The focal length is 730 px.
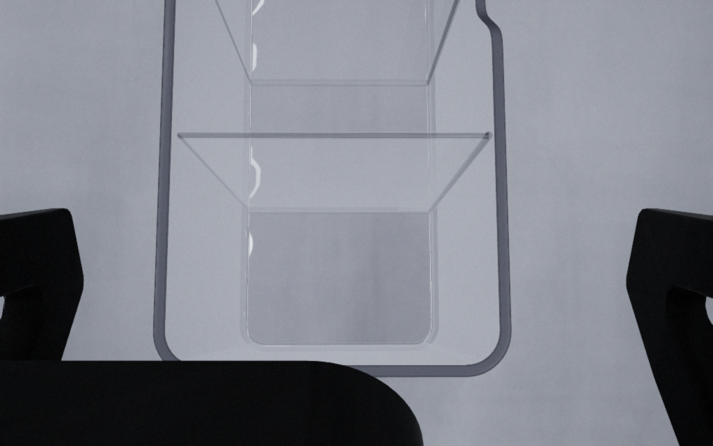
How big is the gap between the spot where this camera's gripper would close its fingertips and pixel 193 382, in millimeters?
83

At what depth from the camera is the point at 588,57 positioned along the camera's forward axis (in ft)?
0.78

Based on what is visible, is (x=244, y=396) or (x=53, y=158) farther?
(x=53, y=158)

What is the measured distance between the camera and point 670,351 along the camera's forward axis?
0.10m

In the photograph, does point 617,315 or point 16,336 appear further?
point 617,315

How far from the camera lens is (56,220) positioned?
0.11 metres

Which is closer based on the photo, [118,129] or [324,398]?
[324,398]

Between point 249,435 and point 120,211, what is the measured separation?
20.9 centimetres

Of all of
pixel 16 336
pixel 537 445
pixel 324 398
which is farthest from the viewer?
pixel 537 445

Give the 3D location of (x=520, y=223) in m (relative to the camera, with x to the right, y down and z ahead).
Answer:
(0.052, 0.000, 0.229)

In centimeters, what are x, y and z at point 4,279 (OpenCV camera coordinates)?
(-4.5, 0.7, 9.4)

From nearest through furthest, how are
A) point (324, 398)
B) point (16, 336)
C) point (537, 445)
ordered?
point (324, 398) → point (16, 336) → point (537, 445)

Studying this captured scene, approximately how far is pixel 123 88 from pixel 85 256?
0.06 meters

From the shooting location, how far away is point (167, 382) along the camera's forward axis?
3.5 cm

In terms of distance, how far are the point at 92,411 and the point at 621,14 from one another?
24.1cm

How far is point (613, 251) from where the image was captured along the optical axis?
0.23 meters

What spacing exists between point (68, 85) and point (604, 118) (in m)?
0.17

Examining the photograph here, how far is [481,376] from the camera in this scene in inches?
8.78

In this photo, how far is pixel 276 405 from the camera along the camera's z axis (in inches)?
1.30

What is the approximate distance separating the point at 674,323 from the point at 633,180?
0.453 ft

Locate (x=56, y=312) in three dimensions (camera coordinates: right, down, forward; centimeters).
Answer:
(-4.5, 1.3, 10.9)

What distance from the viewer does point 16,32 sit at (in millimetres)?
236

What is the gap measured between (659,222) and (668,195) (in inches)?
5.36

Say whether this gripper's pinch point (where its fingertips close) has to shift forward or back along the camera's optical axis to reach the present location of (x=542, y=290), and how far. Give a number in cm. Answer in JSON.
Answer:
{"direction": "forward", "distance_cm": 10.9}

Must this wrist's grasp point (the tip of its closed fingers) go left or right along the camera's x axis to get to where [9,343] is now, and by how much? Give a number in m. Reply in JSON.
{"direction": "left", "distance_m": 0.048}

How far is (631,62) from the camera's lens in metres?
0.24

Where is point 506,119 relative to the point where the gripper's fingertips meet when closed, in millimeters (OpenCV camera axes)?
(48, -37, 116)
